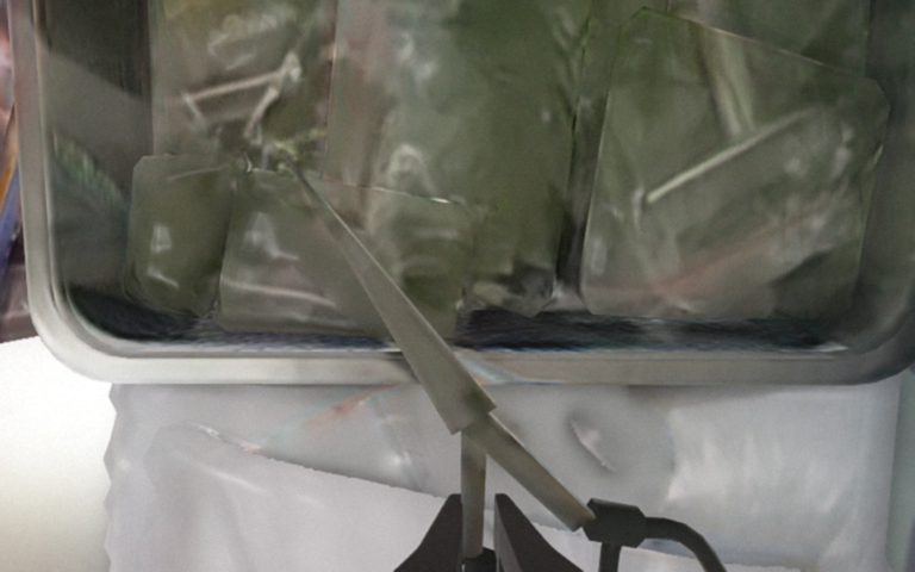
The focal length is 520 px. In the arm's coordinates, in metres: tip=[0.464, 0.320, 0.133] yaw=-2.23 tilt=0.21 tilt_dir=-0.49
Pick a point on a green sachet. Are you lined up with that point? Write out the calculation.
Green sachet: pixel (734, 197)
Spot straight below the gripper: (477, 436)
Offset right in the picture ≈ 0.085 m
Offset up in the picture ≈ 0.083 m
Picture right, in the arm's axes = (cos(yaw), sin(yaw)) = (cos(-2.23), sin(-2.23)) = (-0.612, -0.790)
Picture up, in the arm's axes = (-sin(yaw), cos(yaw)) = (0.790, -0.612)
Move = offset right * picture right + offset up * picture up = 0.085 * (-0.612, -0.790) + 0.083 * (0.790, -0.612) = (0.014, -0.118) m
Target = tip + move = (0.464, 0.320) + (0.014, -0.118) = (0.478, 0.202) m
Length of the move = sqrt(0.014^2 + (-0.118)^2) = 0.119 m
Lined up (within 0.02 m)? 0.119 >= 0.02, so no
